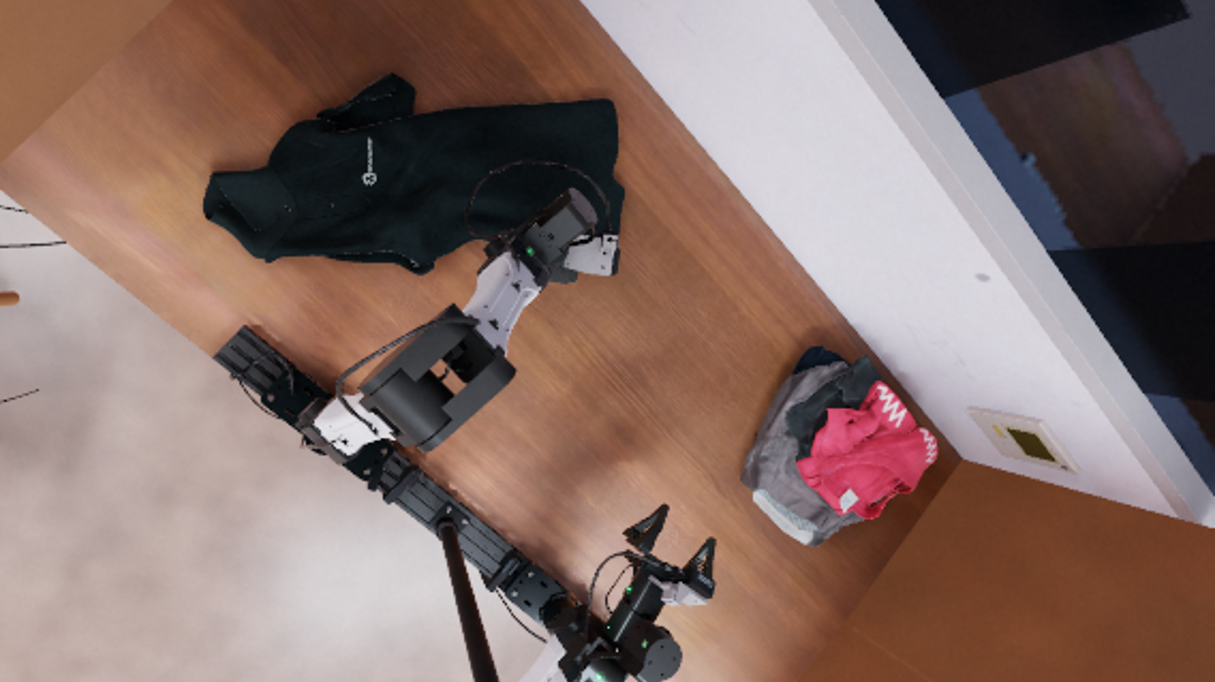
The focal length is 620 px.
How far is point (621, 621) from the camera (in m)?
0.89
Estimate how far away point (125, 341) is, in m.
1.53
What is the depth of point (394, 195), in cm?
94.0
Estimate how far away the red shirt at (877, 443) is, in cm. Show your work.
Real size: about 21.7 cm
Edge pixels: (820, 495), (911, 413)
Size in the image = sqrt((911 - 820)^2 + (495 - 413)^2) = 122 px
Distance from the camera = focal length * real size / size in the image = 620 * 21.7 / 122 = 110.3 cm
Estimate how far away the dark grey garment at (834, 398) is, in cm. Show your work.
Real size: about 19.7 cm
Edge pixels: (795, 436), (871, 363)
Size in the image = sqrt((871 - 795)^2 + (436 - 363)^2) = 105 px
Distance from the camera = focal length * real size / size in the image = 620 * 19.7 / 105 = 116.3 cm
